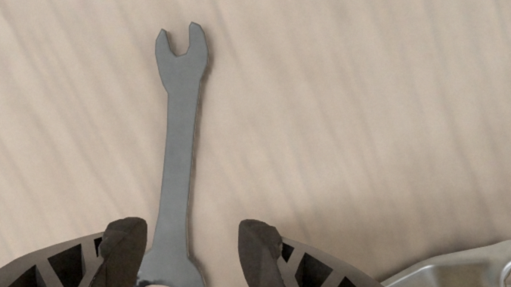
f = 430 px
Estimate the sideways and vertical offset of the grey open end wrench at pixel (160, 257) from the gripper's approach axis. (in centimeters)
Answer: Move 1.4 cm to the left and 2.7 cm down.
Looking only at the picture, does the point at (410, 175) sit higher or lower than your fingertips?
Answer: In the picture, the point at (410, 175) appears higher than the fingertips.
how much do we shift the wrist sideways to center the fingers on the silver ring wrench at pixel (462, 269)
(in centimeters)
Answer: 9.6 cm to the right, more or less.
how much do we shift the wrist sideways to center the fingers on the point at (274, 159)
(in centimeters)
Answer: 2.8 cm to the right, more or less.
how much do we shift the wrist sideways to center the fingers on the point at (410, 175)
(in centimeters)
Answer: 7.9 cm to the right, more or less.
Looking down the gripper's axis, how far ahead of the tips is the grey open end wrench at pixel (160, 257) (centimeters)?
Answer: Something like 4.1 cm.
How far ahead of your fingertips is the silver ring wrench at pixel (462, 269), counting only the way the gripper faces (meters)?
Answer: 0.033 m from the fingertips.
